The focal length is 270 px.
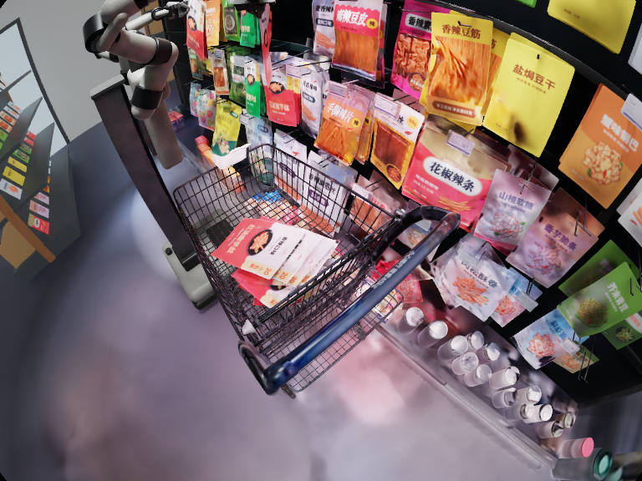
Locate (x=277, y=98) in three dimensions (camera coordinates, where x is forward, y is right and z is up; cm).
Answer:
(103.6, -18.5, 59.8)

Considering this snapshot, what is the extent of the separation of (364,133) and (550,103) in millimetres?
601

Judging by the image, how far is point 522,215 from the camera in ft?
1.944

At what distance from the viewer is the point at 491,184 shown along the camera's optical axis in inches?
23.86

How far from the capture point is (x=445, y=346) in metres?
1.081

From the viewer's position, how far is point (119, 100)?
0.642m

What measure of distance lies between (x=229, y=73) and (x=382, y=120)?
39.38 inches

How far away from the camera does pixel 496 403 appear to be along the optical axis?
94.5cm

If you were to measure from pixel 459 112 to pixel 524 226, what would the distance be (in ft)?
1.182

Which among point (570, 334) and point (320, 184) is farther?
point (320, 184)

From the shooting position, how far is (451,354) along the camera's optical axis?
1029mm

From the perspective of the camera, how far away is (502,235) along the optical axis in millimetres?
670

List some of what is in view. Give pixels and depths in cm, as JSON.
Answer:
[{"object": "green snack bag", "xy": [255, 108], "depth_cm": 113.9}, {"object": "jar", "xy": [517, 410], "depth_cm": 84.4}, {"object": "black wire shopping cart", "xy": [389, 281], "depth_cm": 41.2}]

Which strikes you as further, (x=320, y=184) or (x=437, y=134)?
(x=320, y=184)

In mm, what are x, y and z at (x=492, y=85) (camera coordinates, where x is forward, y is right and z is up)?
(487, 409, 369)

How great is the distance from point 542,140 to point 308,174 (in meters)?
0.930

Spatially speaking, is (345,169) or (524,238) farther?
(345,169)

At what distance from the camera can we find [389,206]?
3.368 feet
